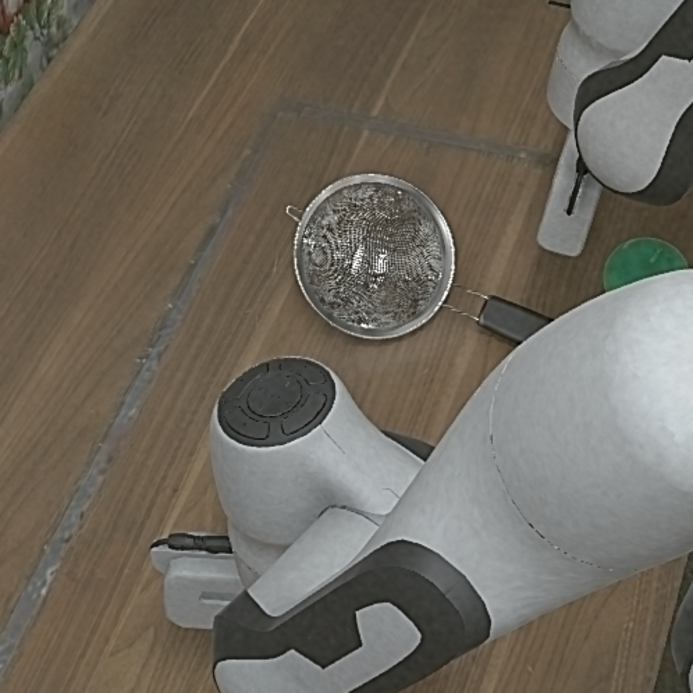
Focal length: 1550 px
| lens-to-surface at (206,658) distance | 3.8 feet |
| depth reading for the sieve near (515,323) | 4.3 feet |
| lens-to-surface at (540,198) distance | 4.7 feet |
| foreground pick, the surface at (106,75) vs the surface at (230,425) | The surface at (230,425) |
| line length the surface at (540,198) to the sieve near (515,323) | 0.5 feet |
